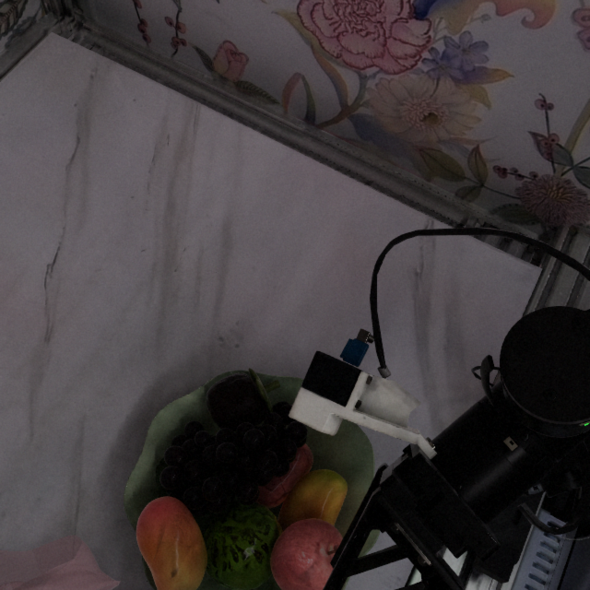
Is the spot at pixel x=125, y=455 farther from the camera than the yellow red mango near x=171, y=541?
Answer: yes
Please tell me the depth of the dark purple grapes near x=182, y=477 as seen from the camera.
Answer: About 59.5cm from the camera.
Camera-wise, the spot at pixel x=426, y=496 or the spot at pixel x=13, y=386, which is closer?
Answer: The spot at pixel x=426, y=496 is in front.
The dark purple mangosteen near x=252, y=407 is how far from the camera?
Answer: Depth: 60.7cm.
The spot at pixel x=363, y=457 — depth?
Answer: It's about 63.6cm away.
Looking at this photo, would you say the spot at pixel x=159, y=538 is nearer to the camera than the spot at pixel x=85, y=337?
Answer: yes
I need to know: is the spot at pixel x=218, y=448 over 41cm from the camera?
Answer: yes
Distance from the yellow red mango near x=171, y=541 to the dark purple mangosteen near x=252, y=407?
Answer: I'd say 13.1cm.
